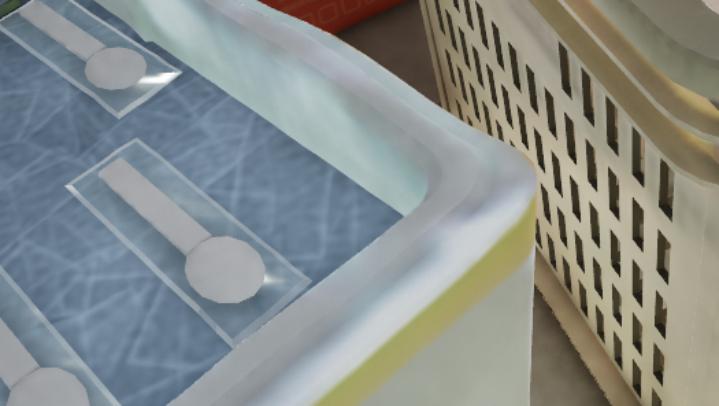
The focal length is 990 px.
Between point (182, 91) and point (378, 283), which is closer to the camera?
point (378, 283)

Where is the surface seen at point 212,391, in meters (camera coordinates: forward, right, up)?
(0.283, -0.042, -0.054)

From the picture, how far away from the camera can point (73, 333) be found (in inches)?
13.70

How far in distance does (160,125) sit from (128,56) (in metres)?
0.05

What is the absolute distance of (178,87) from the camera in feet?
1.42

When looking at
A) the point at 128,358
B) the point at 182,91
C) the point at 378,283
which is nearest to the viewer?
the point at 378,283

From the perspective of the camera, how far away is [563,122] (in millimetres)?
491

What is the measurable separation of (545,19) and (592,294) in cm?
21.2

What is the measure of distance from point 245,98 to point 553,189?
0.670 ft

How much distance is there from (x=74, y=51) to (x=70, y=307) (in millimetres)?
148

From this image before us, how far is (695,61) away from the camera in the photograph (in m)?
0.30

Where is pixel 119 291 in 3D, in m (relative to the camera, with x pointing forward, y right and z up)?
(0.358, -0.087, -0.032)

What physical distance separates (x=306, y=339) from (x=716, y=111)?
0.15 m

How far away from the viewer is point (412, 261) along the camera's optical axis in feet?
1.02

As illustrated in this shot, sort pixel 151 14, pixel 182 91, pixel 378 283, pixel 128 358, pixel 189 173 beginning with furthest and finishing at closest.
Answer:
1. pixel 151 14
2. pixel 182 91
3. pixel 189 173
4. pixel 128 358
5. pixel 378 283

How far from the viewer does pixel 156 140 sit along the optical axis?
41.1 cm

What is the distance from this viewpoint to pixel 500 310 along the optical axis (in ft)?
1.14

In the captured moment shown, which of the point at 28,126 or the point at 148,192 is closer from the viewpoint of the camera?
the point at 148,192

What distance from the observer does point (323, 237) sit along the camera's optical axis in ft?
1.18

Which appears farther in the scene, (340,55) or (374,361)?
(340,55)

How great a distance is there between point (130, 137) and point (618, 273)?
255 mm

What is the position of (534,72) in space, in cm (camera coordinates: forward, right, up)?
(50.2, 8.9, 6.6)

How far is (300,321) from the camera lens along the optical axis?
0.30 meters
